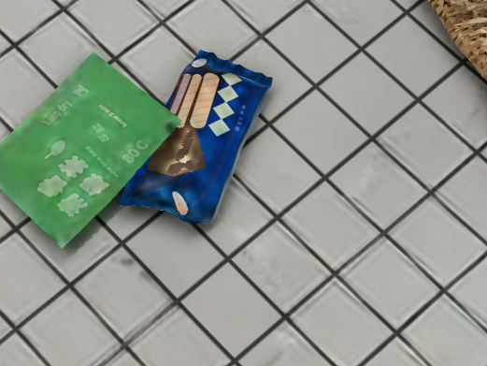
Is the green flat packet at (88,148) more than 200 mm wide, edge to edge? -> no
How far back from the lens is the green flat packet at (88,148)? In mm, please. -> I'd say 906 mm.
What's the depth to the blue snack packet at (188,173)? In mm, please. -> The camera is 894 mm from the blue snack packet at (188,173).
